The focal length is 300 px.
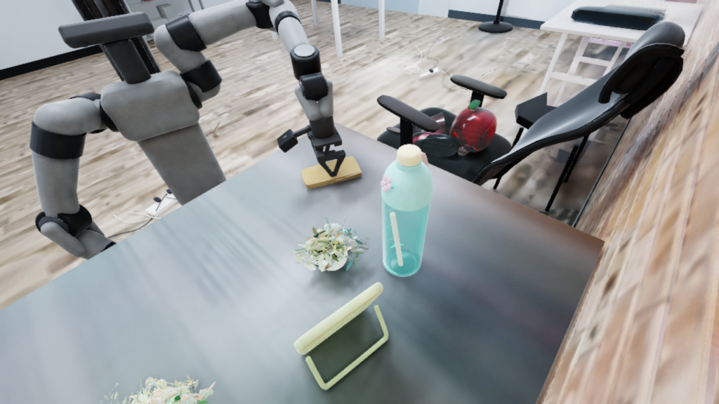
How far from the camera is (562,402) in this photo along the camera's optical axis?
363 millimetres

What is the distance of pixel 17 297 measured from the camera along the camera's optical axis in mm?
1490

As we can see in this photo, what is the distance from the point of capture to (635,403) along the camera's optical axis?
228 mm

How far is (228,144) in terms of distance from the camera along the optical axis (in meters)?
2.38

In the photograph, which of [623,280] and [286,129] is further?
[286,129]

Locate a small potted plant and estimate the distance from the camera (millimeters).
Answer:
(331, 254), 552 millimeters

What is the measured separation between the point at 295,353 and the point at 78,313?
43.6cm

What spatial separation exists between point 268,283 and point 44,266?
1867 millimetres

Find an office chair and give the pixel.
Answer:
(585, 110)

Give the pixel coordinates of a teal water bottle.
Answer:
(401, 233)

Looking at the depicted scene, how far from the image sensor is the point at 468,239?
24.84 inches

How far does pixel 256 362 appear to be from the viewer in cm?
48.2

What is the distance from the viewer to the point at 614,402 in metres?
0.26

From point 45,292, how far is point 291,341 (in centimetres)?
53.2

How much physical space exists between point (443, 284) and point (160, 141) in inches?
33.59

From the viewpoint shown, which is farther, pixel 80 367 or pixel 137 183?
pixel 137 183

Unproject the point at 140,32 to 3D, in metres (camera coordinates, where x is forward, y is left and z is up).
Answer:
(0.701, 0.519, 0.401)

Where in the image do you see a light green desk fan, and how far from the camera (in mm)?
[333,321], 363 mm

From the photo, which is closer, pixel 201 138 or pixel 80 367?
pixel 80 367

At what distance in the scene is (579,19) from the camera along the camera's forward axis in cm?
158.8

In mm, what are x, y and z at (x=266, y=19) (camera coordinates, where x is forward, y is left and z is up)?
(786, 246, 484)
